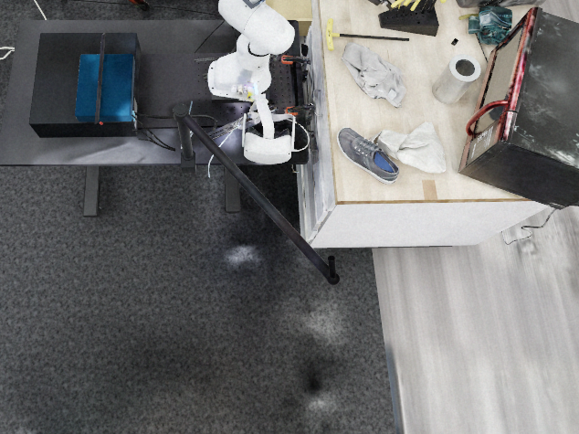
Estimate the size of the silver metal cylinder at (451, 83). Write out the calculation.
True span: about 17.8 cm
Edge pixels: (438, 100), (473, 57)
Span in pixels = sqrt((473 - 438)^2 + (100 - 57)^2) = 55 px
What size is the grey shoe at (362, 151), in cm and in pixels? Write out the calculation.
True span: about 23.3 cm
Edge pixels: (337, 134), (398, 176)
Span in pixels = sqrt((398 - 337)^2 + (176 - 134)^2) = 74 px
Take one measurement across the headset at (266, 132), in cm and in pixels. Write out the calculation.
True span: about 22.1 cm
Edge pixels: (266, 98), (266, 164)
Span in pixels = 164 - 98 = 66 px
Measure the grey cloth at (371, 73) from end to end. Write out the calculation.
True span: about 25.5 cm
Edge pixels: (342, 54), (404, 95)
Span in pixels = sqrt((404 - 342)^2 + (95 - 54)^2) = 74 px
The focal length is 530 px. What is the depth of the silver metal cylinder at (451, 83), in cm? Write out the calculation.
Distance = focal length * true span / span in pixels = 530 * 17.8 / 55 = 171.5 cm
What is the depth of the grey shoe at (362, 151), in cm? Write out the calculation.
Distance = focal length * true span / span in pixels = 530 * 23.3 / 74 = 166.9 cm
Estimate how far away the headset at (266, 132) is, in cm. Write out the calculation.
Distance = focal length * true span / span in pixels = 530 * 22.1 / 66 = 177.5 cm
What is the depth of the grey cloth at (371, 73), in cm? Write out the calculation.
Distance = focal length * true span / span in pixels = 530 * 25.5 / 74 = 182.6 cm
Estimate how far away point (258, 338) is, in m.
2.34
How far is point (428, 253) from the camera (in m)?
2.51
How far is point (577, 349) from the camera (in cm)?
237.1
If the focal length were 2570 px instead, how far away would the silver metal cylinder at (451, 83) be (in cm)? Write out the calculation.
Distance = focal length * true span / span in pixels = 2570 * 17.8 / 55 = 831.7 cm
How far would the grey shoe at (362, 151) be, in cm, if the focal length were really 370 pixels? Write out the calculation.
Distance = focal length * true span / span in pixels = 370 * 23.3 / 74 = 116.5 cm
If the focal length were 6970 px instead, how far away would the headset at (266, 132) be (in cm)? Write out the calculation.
Distance = focal length * true span / span in pixels = 6970 * 22.1 / 66 = 2333.9 cm
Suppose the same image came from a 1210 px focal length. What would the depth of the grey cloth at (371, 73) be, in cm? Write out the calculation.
Distance = focal length * true span / span in pixels = 1210 * 25.5 / 74 = 417.0 cm
